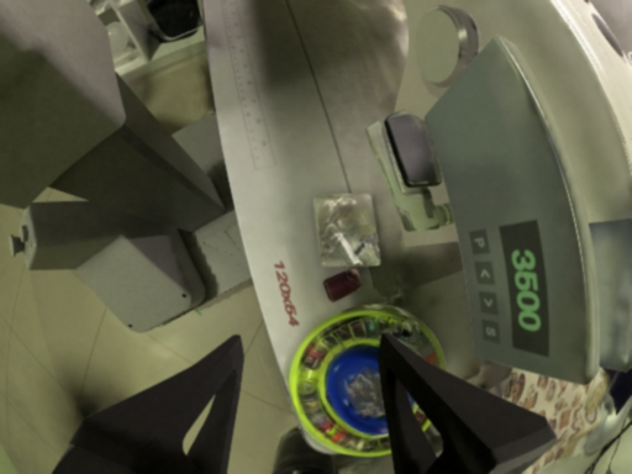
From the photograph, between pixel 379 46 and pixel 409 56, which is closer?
pixel 409 56

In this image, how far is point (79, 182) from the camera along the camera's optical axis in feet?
0.766

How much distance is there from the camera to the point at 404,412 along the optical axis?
0.276 feet

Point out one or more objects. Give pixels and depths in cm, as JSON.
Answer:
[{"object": "sewing machine dial", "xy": [436, 37], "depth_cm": 11.0}, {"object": "cream printed fabric", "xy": [589, 394], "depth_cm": 18.8}, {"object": "small clear case", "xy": [353, 224], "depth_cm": 24.5}, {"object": "black rectangular block", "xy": [406, 179], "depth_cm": 14.2}, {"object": "neon green bobbin ring", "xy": [307, 400], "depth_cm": 21.8}]

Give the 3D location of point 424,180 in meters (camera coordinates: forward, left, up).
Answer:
(0.141, -0.059, 0.031)

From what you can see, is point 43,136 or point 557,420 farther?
point 557,420

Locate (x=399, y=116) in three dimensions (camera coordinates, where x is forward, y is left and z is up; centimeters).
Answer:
(14.6, -4.8, 7.0)

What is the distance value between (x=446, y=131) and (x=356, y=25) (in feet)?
0.844

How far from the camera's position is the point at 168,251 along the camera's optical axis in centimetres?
59.4

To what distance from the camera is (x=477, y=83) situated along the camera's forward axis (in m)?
0.098

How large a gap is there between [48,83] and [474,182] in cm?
25.8

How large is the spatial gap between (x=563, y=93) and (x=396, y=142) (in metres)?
0.092

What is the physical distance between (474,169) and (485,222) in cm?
2.7

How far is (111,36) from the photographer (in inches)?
26.87

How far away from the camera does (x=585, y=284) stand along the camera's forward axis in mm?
66

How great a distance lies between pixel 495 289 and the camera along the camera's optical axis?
11.7 cm

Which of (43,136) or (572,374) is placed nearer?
(572,374)

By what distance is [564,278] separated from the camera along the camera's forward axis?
0.249ft
